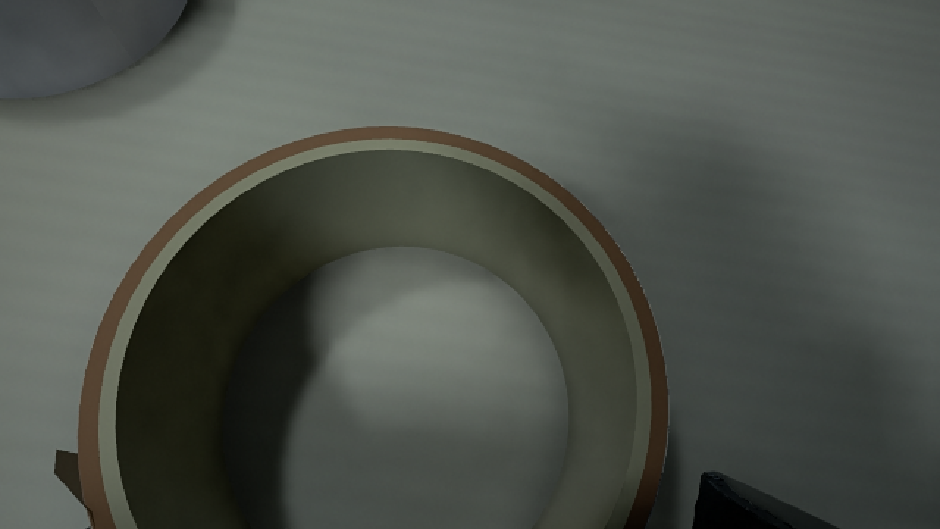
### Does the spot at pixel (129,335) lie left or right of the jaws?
left

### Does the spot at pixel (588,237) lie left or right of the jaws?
right

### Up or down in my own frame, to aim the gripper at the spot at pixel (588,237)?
up

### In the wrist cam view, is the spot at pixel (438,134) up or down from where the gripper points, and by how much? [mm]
up by 60 mm

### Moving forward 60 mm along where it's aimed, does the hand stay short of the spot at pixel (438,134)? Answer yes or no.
no

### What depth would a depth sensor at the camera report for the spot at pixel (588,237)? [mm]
92 mm

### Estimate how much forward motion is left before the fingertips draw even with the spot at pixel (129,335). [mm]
5 mm

